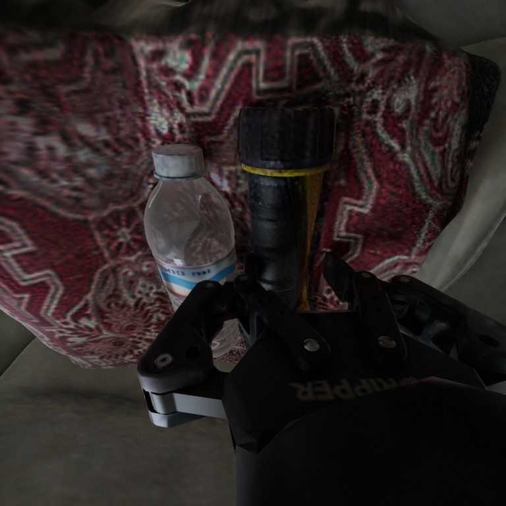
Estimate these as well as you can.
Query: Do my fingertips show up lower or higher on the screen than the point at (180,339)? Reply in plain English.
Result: In the image, the fingertips appear higher than the point at (180,339).
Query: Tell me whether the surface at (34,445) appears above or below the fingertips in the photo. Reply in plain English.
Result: In the photo, the surface at (34,445) is below the fingertips.
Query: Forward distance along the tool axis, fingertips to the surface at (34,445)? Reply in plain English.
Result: The surface at (34,445) lies ahead of the gripper tips, along the gripper axis, by 0.007 m.
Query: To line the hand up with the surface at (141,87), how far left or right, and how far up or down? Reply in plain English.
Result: The planar move that aligns the end effector with the surface at (141,87) is 0.094 m left and 0.114 m up.
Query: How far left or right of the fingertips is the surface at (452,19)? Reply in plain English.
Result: The arm's lateral step to align the jaws with the surface at (452,19) is 0.102 m right.
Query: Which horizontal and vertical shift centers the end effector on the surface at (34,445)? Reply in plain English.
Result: Depth aside, aligning with the surface at (34,445) needs a move of 0.283 m left and 0.235 m down.
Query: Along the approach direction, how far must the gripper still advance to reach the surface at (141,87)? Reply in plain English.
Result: In the pointing direction, the distance still to close between the jaws and the surface at (141,87) is 0.011 m.
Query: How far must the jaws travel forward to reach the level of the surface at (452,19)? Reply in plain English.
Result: The surface at (452,19) lies ahead of the gripper tips, along the gripper axis, by 0.026 m.
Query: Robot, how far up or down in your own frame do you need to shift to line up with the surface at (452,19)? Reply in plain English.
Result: On the wrist cam picture, the surface at (452,19) is away from where the fingers aim, vertically, by 0.156 m up.
